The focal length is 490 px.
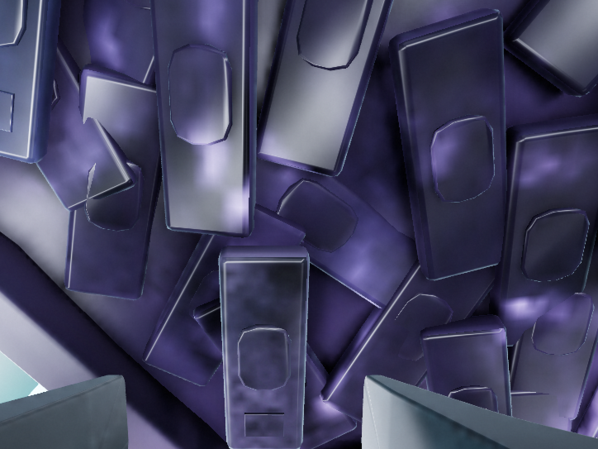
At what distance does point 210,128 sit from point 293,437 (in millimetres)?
65

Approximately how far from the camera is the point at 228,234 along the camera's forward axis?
3.42 inches

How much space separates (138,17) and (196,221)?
0.034m

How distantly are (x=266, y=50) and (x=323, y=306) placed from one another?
0.053 meters

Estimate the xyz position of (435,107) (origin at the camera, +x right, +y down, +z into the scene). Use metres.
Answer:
(0.021, -0.018, 0.078)

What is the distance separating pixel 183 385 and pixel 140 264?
3.3 centimetres

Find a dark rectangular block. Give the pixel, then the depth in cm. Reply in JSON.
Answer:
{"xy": [276, 384], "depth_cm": 9.4}

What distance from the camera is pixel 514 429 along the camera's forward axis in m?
0.043

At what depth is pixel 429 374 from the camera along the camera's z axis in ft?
0.340

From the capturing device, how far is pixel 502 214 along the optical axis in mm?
90

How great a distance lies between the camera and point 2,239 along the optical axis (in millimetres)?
98

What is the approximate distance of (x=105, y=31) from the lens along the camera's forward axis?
77 mm

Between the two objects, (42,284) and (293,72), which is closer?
(293,72)

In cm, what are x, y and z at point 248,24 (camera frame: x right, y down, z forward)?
(-0.8, -2.9, 7.2)

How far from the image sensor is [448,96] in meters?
0.077

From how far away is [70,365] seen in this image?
0.095m

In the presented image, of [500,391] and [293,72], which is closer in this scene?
[293,72]

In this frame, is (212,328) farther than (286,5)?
Yes
